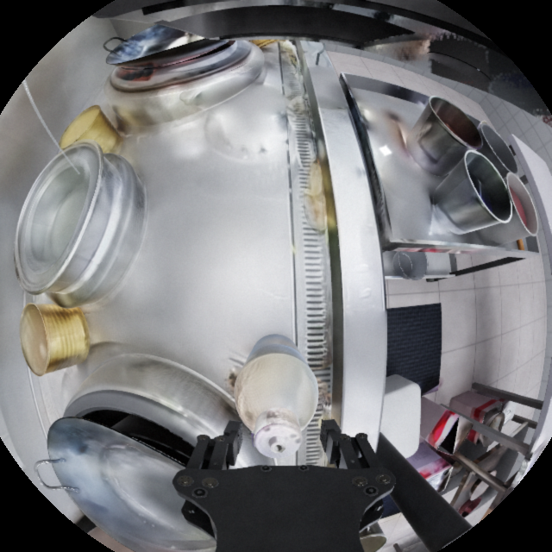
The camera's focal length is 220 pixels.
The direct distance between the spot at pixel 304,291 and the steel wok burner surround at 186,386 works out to 28.1 cm.
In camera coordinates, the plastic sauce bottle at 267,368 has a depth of 18.1 cm.
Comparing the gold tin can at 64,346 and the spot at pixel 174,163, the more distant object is the spot at pixel 174,163.
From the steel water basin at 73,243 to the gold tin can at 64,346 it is 22.9 cm.
